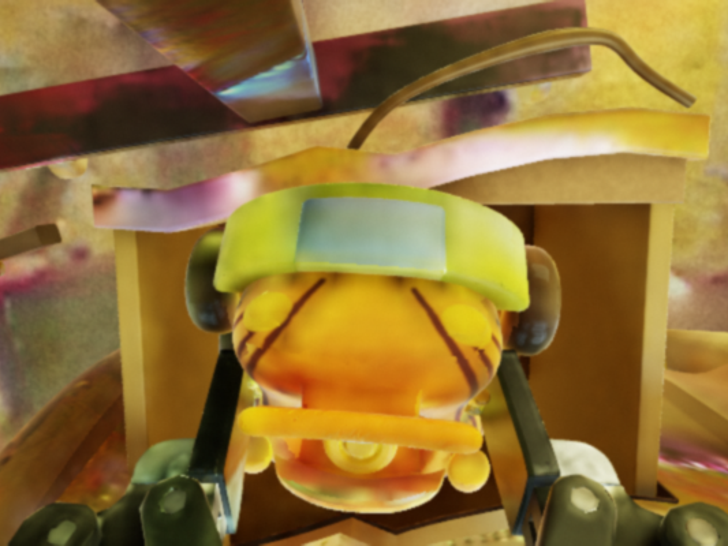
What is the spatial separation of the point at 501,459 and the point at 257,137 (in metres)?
0.625

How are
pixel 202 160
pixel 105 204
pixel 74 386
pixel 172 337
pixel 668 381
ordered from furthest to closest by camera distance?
pixel 202 160
pixel 668 381
pixel 74 386
pixel 172 337
pixel 105 204

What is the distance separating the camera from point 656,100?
704 mm

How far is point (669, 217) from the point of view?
0.630 ft

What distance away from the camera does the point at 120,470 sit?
0.808ft

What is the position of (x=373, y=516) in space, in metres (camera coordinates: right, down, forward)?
(0.005, 0.142, 0.330)

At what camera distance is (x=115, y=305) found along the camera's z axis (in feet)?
2.354

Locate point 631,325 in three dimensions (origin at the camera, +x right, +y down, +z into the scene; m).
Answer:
(0.094, 0.019, 0.205)

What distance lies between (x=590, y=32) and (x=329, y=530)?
192mm

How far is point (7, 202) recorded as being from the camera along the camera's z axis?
69.8 centimetres

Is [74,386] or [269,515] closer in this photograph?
[74,386]

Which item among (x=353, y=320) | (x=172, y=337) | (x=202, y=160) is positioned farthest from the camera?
(x=202, y=160)

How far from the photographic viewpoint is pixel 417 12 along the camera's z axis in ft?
2.243

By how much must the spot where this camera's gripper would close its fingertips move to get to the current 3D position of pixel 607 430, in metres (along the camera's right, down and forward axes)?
(0.094, 0.038, 0.074)

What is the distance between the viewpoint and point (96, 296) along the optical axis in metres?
0.716

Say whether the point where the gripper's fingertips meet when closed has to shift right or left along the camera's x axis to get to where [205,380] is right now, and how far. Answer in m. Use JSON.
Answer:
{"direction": "left", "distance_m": 0.079}

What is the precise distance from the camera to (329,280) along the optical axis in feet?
0.393

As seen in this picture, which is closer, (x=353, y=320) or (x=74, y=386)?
(x=353, y=320)

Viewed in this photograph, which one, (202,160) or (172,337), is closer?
(172,337)

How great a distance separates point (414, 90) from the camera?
0.198 metres

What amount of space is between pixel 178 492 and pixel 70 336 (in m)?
0.711

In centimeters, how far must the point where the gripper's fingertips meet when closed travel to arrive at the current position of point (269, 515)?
22.1

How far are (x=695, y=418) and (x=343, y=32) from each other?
1.871ft

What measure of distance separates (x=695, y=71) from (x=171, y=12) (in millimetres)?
675

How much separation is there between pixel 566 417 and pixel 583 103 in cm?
54.2

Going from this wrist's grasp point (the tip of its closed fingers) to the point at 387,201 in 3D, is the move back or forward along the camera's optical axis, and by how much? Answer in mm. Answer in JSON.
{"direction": "back", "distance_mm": 28}

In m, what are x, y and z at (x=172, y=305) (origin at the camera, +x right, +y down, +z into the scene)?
(-0.078, 0.013, 0.227)
